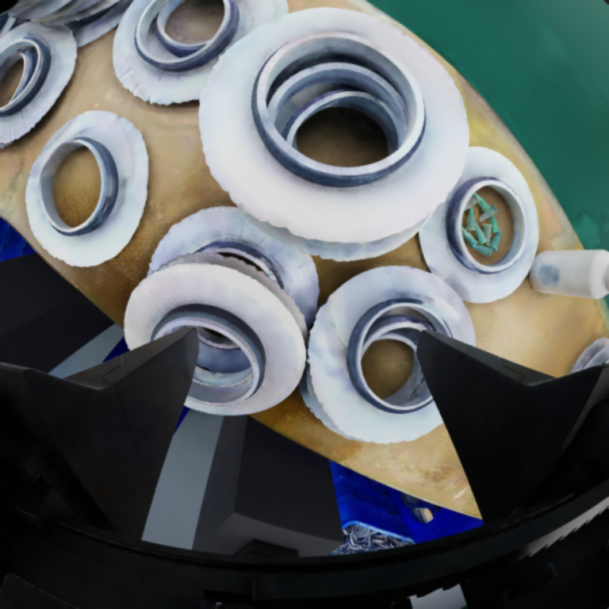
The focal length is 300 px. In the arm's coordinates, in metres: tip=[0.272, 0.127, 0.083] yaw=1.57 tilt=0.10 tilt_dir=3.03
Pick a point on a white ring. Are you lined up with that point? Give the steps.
White ring: pixel (255, 317)
Where the gripper would land: (299, 291)
Gap right in the image ≈ -0.024 m
Gap up in the image ≈ -0.006 m
Image right, in the arm's axes = (cos(yaw), sin(yaw)) = (cos(1.57), sin(1.57)) = (0.001, 1.000)
Image up, in the arm's axes = (-sin(yaw), cos(yaw)) = (-1.000, 0.001)
Move = gap right × image right + gap up × image up = -0.024 × (0.001, 1.000) + (-0.006) × (-1.000, 0.001) = (0.006, -0.024) m
Goal = tip + move = (0.272, 0.127) + (0.006, -0.024) = (0.278, 0.103) m
Length of the move = √(0.006² + (-0.024)²) = 0.025 m
Lined up (within 0.02 m)? 0.025 ≥ 0.02, so no
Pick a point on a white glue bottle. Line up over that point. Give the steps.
White glue bottle: pixel (585, 282)
Where the gripper would land: (299, 291)
Gap right in the image ≈ 0.182 m
Gap up in the image ≈ 0.025 m
Image right, in the arm's axes = (cos(yaw), sin(yaw)) = (cos(1.57), sin(1.57)) = (0.001, 1.000)
Image up, in the arm's axes = (-sin(yaw), cos(yaw)) = (-1.000, 0.001)
Move = gap right × image right + gap up × image up = 0.182 × (0.001, 1.000) + 0.025 × (-1.000, 0.001) = (-0.025, 0.182) m
Goal = tip + move = (0.272, 0.127) + (-0.025, 0.182) = (0.247, 0.309) m
Length of the move = √((-0.025)² + 0.182²) = 0.184 m
Lined up before the move (within 0.02 m)? 0.184 ≥ 0.02, so no
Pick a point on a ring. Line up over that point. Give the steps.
Ring: pixel (120, 147)
Where the gripper would land: (299, 291)
Gap right in the image ≈ -0.119 m
Gap up in the image ≈ 0.095 m
Image right, in the arm's axes = (cos(yaw), sin(yaw)) = (cos(1.57), sin(1.57)) = (0.001, 1.000)
Image up, in the arm's axes = (-sin(yaw), cos(yaw)) = (-1.000, 0.001)
Move = gap right × image right + gap up × image up = -0.119 × (0.001, 1.000) + 0.095 × (-1.000, 0.001) = (-0.095, -0.119) m
Goal = tip + move = (0.272, 0.127) + (-0.095, -0.119) = (0.177, 0.008) m
Length of the move = √((-0.095)² + (-0.119)²) = 0.152 m
Lined up before the move (within 0.02 m)? 0.152 ≥ 0.02, so no
